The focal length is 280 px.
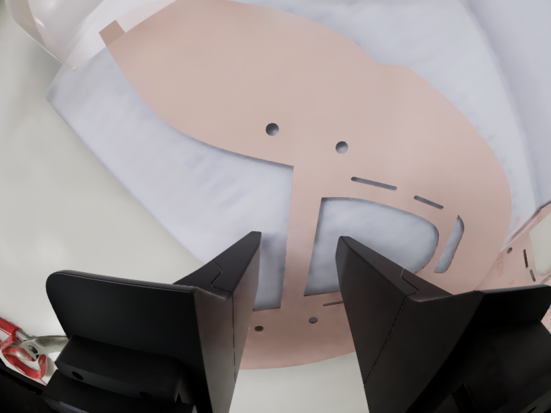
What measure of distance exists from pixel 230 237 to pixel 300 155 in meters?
0.045

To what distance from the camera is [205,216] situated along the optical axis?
0.111 metres

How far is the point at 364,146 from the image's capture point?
0.095m

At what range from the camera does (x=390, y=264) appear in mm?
79

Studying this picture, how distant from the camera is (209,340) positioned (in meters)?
0.042

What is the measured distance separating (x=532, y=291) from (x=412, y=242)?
8.0cm

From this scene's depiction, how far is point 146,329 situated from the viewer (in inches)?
1.44

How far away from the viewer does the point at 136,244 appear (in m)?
0.126

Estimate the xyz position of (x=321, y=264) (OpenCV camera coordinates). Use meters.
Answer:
(0.020, 0.026, 0.120)

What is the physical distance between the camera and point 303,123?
9.2 centimetres

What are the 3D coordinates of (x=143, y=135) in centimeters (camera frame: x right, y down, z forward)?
(-5.1, -2.8, 9.7)

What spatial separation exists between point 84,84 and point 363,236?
0.134 meters

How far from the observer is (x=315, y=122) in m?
0.092

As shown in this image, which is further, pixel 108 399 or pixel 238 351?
pixel 238 351

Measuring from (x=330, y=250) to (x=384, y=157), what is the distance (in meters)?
0.046

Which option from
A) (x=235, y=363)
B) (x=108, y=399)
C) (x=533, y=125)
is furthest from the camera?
(x=533, y=125)

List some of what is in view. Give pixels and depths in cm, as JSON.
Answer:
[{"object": "red handled scissors", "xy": [41, 346], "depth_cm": 16.0}]

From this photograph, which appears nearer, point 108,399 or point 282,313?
point 108,399
